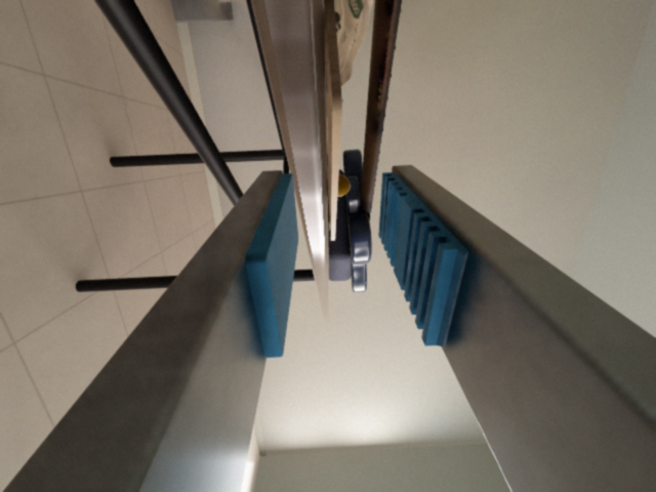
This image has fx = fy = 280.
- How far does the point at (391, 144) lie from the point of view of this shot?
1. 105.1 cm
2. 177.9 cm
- 2
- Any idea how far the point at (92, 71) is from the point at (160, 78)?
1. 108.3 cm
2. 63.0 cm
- 1
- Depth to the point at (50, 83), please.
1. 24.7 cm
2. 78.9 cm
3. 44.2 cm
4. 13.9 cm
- 2
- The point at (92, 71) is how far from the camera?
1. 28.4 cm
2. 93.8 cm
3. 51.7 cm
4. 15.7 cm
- 2
